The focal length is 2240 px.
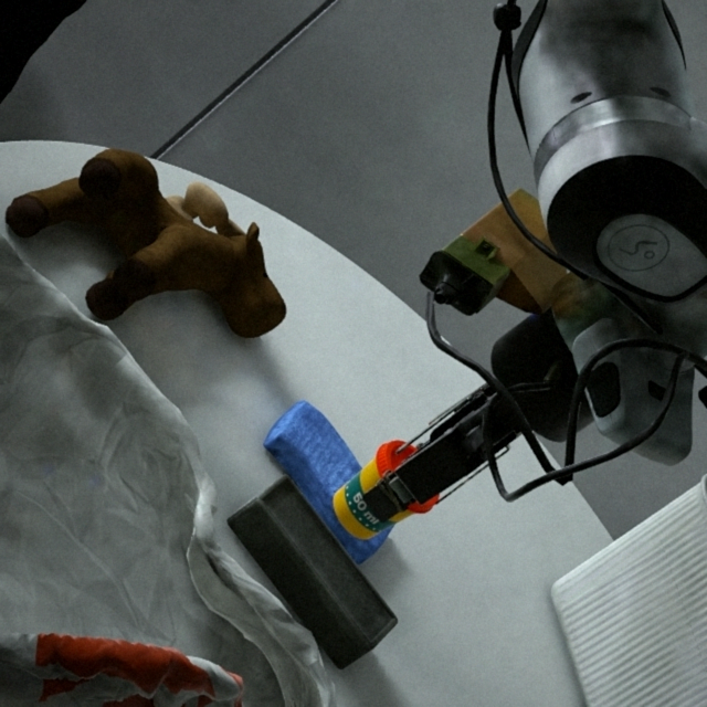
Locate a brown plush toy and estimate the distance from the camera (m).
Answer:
(173, 244), 1.505 m

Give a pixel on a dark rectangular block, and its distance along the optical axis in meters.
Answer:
[291,547], 1.454 meters

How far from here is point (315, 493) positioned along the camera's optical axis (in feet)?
5.065

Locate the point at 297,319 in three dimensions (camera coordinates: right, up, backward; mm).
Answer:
(-42, 25, -1678)

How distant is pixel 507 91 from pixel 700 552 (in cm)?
61.0

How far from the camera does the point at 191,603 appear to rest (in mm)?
1387

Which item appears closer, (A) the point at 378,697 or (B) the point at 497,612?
(A) the point at 378,697

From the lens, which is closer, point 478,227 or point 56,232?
point 478,227

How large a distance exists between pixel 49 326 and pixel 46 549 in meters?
0.142

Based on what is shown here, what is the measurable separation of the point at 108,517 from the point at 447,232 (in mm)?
827

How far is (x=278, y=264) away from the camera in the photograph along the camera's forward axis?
5.588ft

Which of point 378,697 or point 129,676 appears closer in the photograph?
point 129,676

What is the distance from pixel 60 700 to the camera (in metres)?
1.103

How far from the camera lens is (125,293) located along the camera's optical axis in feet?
4.817

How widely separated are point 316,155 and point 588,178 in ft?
3.346

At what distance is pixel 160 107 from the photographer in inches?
89.54

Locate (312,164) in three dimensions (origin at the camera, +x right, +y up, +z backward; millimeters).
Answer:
(-41, 186, -2197)

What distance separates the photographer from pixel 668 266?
1.217m

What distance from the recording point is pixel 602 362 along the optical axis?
4.206 ft
